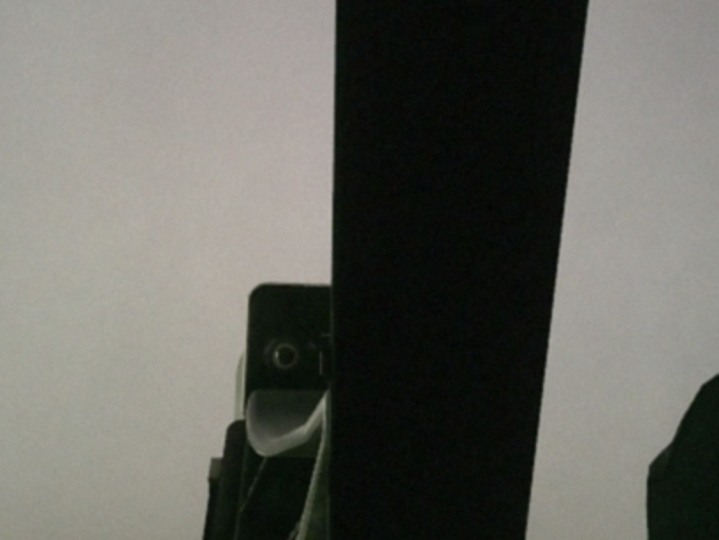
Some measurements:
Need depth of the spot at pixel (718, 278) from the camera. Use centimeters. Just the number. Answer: 59.7
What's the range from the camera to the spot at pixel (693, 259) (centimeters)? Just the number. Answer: 59.7
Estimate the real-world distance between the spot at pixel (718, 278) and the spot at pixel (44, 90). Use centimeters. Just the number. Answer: 33.1
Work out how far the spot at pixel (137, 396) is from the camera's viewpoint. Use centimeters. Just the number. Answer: 64.1
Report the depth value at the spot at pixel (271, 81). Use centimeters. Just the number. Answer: 61.5
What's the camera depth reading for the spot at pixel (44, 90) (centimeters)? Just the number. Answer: 63.1
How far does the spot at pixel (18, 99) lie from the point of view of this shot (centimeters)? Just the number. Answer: 63.3
